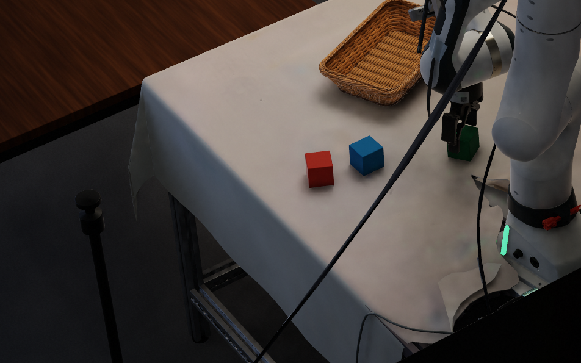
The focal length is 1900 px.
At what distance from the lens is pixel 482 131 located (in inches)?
149.88

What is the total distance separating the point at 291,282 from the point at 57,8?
3.192ft

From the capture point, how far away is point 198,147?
3.877 meters

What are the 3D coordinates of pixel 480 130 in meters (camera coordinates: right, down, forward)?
(0.382, -0.102, 3.809)

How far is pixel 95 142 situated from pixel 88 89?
1044mm

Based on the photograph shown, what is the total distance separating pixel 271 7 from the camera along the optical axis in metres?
4.228

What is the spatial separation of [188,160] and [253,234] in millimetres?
257

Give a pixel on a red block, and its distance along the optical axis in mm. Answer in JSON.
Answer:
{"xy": [322, 174], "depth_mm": 3690}

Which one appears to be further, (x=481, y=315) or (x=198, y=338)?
(x=198, y=338)

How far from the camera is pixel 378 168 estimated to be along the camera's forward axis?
3.734 m

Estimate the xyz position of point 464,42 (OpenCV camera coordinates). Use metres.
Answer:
(0.315, -0.253, 3.446)

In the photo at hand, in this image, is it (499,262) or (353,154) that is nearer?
(499,262)

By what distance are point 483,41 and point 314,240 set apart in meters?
0.592

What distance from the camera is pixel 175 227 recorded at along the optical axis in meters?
4.252

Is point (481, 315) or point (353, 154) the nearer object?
point (481, 315)

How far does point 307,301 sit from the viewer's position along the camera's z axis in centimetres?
368.3

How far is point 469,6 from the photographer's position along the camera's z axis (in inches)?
130.66

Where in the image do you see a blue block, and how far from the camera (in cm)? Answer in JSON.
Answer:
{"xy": [362, 151], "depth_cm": 370.5}

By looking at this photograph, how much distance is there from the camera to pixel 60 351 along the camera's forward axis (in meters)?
4.479
